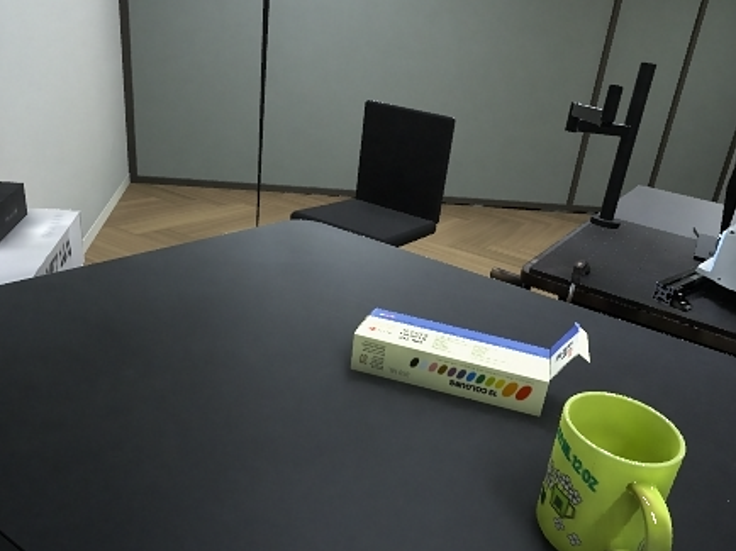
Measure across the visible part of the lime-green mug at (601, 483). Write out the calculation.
Real span ≈ 8.6 cm
Opposite edges: (547, 469), (666, 501)
Span in pixels = √((666 - 547)² + (501 - 469)²) = 123 px
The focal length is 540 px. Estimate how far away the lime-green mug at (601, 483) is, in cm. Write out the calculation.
Depth = focal length × real span / span in pixels = 540 × 8.6 / 123 = 37.8 cm
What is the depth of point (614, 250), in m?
1.136
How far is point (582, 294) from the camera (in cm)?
90.3
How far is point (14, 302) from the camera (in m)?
0.592
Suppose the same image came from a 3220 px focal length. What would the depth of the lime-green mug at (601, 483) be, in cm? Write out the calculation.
Depth = focal length × real span / span in pixels = 3220 × 8.6 / 123 = 225.1 cm
